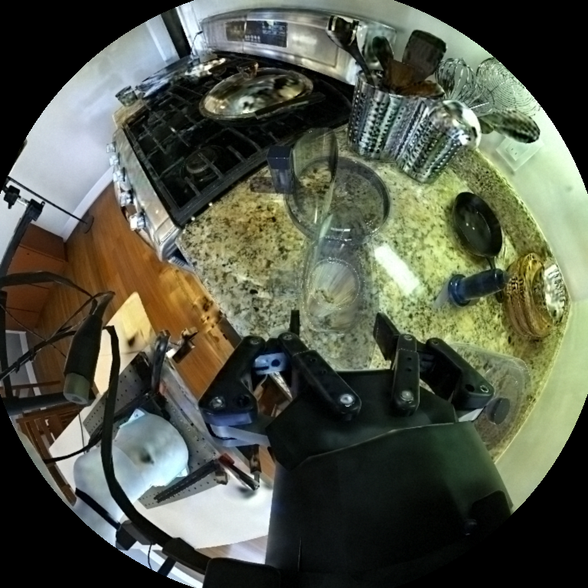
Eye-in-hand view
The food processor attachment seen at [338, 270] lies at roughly 18.0 centimeters from the camera.
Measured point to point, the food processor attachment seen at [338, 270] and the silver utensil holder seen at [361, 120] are 34.5 centimeters apart.
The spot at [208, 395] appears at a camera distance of 7.4 centimeters.
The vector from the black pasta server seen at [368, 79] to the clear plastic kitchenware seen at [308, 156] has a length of 21.5 centimeters.
